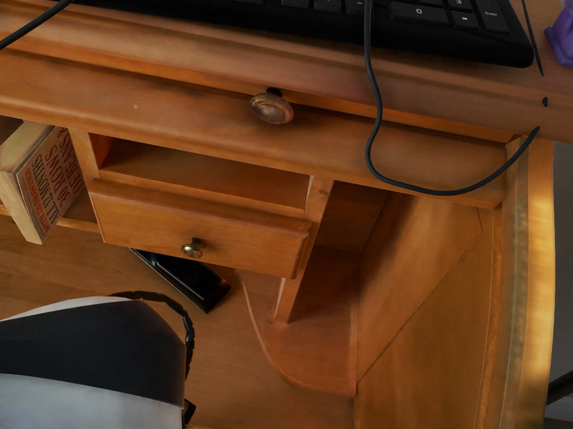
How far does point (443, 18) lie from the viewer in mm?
265

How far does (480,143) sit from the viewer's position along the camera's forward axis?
291 mm

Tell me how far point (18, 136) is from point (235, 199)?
20.3 centimetres

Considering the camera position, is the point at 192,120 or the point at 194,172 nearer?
the point at 192,120

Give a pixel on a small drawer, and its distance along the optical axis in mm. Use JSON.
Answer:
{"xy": [277, 238], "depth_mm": 414}

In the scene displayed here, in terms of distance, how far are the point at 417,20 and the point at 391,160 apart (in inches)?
3.25

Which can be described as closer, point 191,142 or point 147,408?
point 147,408

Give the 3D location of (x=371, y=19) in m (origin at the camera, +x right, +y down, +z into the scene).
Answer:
(0.049, -0.113, 0.258)

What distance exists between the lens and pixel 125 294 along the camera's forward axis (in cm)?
35.9

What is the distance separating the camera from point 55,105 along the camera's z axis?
275 millimetres

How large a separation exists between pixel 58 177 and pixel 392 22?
0.350m

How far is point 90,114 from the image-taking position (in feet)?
0.902

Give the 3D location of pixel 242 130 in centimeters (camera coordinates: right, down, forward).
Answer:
(-2.8, -5.3, 28.0)

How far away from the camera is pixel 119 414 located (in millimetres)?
186

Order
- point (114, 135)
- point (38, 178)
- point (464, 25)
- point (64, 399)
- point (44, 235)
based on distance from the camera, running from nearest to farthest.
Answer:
point (64, 399) → point (464, 25) → point (114, 135) → point (38, 178) → point (44, 235)

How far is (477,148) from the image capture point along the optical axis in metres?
0.289

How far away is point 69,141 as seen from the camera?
44.0 centimetres

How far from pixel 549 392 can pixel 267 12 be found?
27.16 inches
